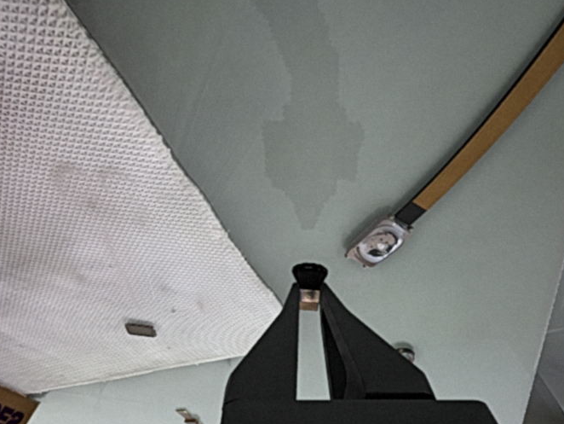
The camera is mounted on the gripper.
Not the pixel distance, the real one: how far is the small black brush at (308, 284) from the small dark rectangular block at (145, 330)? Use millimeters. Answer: 200
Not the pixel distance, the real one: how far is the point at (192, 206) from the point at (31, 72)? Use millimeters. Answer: 95
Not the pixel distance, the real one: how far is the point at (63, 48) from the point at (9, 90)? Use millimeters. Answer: 41
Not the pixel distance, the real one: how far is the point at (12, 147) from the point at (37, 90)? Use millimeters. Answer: 44
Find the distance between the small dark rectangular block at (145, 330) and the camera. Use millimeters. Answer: 251
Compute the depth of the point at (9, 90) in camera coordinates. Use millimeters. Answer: 134
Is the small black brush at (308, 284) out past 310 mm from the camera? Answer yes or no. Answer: No.
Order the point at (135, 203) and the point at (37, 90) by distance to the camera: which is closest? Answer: point at (37, 90)
